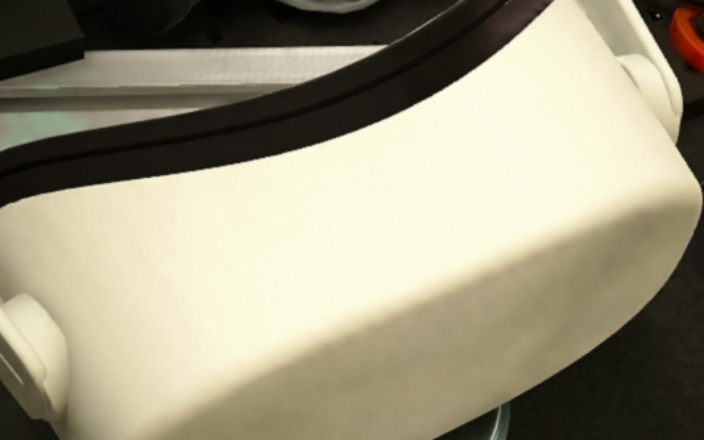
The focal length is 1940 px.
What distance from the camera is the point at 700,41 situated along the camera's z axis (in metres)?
0.678

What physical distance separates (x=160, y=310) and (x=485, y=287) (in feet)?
0.253

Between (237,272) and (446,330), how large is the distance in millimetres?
55

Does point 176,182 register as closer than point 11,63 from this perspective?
Yes

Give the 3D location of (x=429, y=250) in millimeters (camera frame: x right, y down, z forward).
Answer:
(18, 7, 449)

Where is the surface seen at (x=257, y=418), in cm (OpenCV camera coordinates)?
(-2.2, 4.6, 45.1)

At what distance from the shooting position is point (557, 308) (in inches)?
19.34

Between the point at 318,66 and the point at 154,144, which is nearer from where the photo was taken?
the point at 154,144

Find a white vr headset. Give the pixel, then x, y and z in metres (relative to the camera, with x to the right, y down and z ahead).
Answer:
(290, 250), at (-0.014, 0.007, 0.445)

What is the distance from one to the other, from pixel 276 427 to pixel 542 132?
9.7 centimetres

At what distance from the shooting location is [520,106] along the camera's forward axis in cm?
47.6

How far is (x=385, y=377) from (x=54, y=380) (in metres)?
0.079

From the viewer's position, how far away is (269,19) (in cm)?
67.7

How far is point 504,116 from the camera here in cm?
47.3

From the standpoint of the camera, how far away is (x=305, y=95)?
0.471m

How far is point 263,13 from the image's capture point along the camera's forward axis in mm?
678

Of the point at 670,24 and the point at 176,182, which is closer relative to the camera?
the point at 176,182

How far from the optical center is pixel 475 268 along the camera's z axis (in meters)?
0.451
